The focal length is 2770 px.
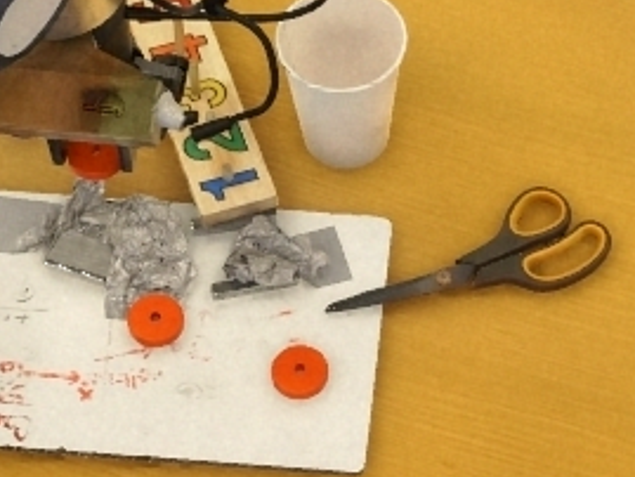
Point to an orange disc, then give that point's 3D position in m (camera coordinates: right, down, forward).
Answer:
(317, 371), at (0.000, 0.087, 1.803)

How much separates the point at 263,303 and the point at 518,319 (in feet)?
0.558

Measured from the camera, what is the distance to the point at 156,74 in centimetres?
169.0

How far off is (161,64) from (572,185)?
13.67 inches

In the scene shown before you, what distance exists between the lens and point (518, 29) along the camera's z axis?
1979 mm

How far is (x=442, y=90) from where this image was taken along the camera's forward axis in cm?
195.1

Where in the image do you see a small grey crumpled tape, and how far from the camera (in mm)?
(256,263), 1843 mm

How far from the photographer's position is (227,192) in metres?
1.873

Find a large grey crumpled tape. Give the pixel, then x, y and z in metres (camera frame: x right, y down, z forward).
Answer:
(149,249), at (-0.112, 0.007, 1.864)

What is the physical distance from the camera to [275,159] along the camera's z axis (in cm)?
192.3

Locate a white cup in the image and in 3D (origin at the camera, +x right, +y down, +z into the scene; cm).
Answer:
(324,76), at (0.5, -11.2, 192.6)

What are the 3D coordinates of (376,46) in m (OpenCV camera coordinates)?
(0.040, -0.132, 1.895)

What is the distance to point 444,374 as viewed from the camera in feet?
5.968

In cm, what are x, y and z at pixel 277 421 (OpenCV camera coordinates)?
(-2.6, 11.8, 179.3)

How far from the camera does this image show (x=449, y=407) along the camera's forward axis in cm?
180.5

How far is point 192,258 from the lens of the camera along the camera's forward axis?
1869mm

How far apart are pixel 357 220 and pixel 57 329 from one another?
216 millimetres
